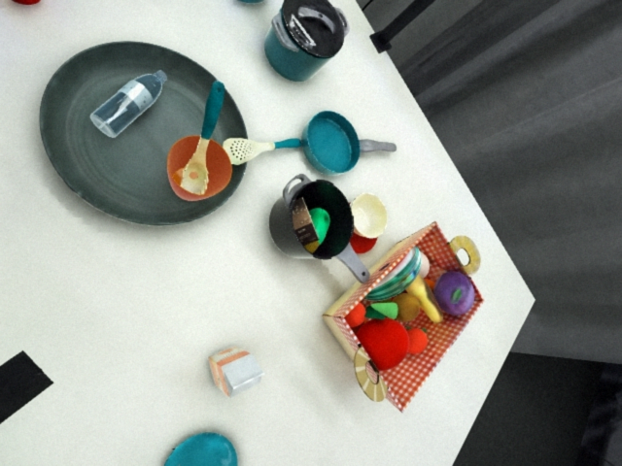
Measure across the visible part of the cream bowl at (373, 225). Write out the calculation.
True size ≈ 8.0 cm
Edge pixels: (366, 193), (372, 237)
Size in the image = √((372 − 366)² + (237 − 193)²) = 44 px
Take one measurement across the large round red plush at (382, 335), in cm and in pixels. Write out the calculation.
True size ≈ 8.9 cm
Edge pixels: (365, 310), (400, 362)
Size in the image = √((400 − 365)² + (362 − 310)²) = 63 px
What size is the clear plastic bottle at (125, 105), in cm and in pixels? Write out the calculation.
True size ≈ 11.7 cm
Edge pixels: (99, 129), (163, 71)
Size in the image = √((163 − 99)² + (129 − 71)²) = 86 px
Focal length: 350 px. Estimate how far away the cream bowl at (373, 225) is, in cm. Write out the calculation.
Distance from the camera = focal length × true size / size in the image = 350 × 8.0 / 44 = 63.6 cm
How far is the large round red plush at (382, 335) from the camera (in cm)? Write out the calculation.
Distance from the camera = focal length × true size / size in the image = 350 × 8.9 / 63 = 49.4 cm
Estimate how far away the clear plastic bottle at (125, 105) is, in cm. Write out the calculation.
Distance from the camera = focal length × true size / size in the image = 350 × 11.7 / 86 = 47.6 cm
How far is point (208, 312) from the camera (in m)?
0.49
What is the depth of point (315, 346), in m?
0.57
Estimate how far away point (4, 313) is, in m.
0.39
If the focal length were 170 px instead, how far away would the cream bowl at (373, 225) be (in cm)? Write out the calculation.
Distance from the camera = focal length × true size / size in the image = 170 × 8.0 / 44 = 30.9 cm
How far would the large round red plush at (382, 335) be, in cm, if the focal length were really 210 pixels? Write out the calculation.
Distance from the camera = focal length × true size / size in the image = 210 × 8.9 / 63 = 29.7 cm
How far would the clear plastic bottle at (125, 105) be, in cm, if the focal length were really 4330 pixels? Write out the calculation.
Distance from the camera = focal length × true size / size in the image = 4330 × 11.7 / 86 = 589.1 cm
